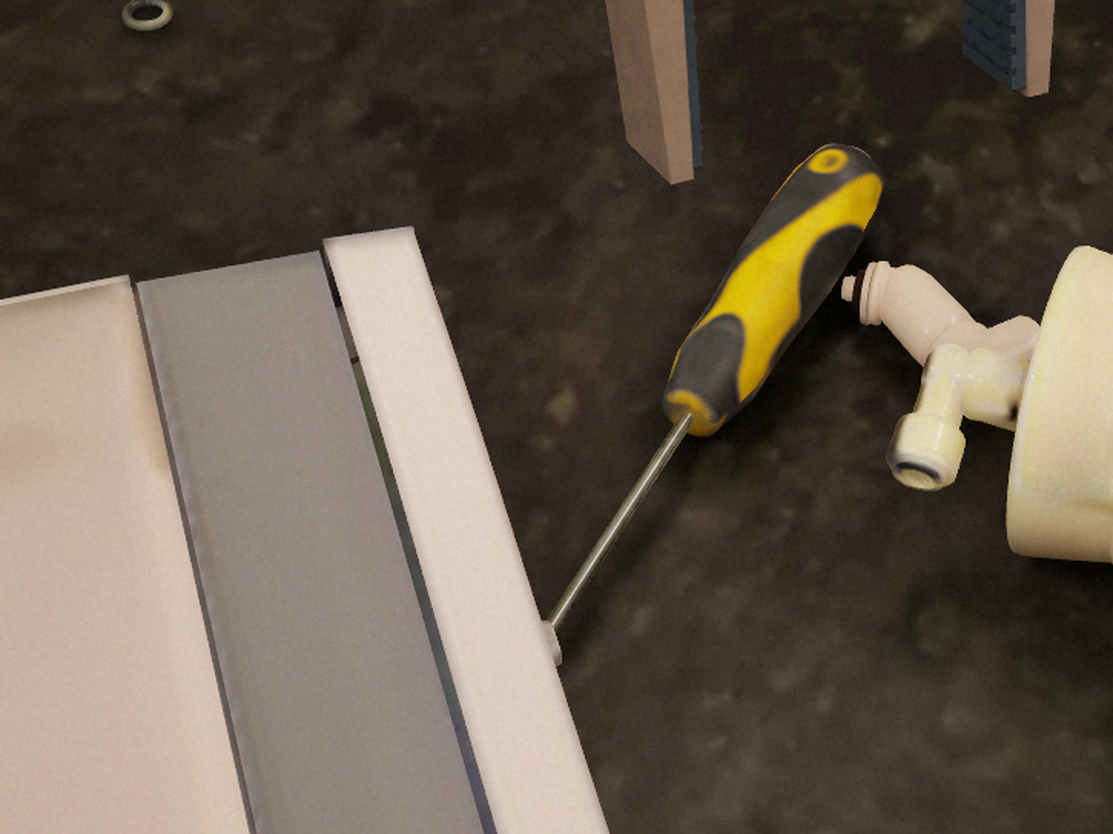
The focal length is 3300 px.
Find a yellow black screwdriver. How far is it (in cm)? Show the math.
Pixel: (756, 297)
Endpoints: (672, 367), (739, 411)
Size in pixels = √((739 − 672)² + (411 − 367)²) = 80 px
Real size ≈ 1.7 cm
Distance from the camera = focal length × real size ÷ size in pixels = 3300 × 1.7 ÷ 80 = 70.1 cm
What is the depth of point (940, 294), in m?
0.72
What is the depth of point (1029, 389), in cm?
63.9
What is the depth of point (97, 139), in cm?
78.7
